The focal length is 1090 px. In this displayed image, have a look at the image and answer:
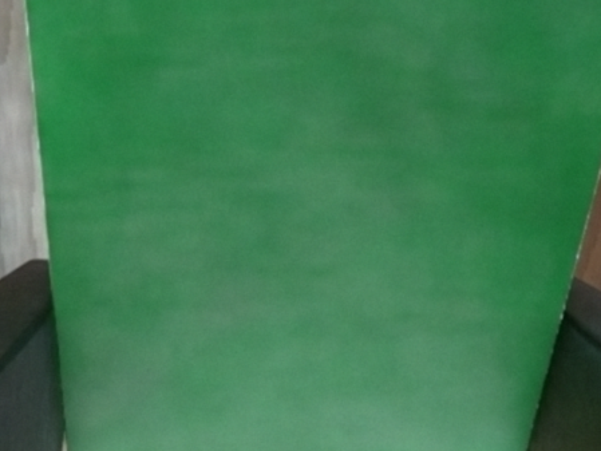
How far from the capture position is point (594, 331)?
90 millimetres

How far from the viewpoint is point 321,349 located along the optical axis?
0.302 feet

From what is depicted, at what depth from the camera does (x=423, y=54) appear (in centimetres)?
7.6

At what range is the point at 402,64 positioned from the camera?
0.08m

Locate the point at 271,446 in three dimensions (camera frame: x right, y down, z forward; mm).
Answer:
(-3, 20, 99)

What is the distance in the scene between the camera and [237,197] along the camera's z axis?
82mm

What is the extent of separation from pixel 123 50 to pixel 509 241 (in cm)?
3.4

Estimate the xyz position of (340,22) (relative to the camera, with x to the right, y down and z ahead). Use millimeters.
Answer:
(3, -14, 74)

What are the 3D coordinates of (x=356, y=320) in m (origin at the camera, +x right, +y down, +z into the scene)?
(0.005, 0.008, 0.090)

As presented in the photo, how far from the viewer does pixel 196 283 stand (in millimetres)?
87

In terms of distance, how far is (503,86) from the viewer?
3.07 inches

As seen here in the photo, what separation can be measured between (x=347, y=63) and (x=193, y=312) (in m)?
0.03

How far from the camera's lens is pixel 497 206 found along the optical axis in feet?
0.28

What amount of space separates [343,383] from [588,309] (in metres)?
0.02

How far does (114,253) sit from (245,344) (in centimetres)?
1.4

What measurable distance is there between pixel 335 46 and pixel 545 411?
0.134 ft

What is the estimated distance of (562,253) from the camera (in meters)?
0.09
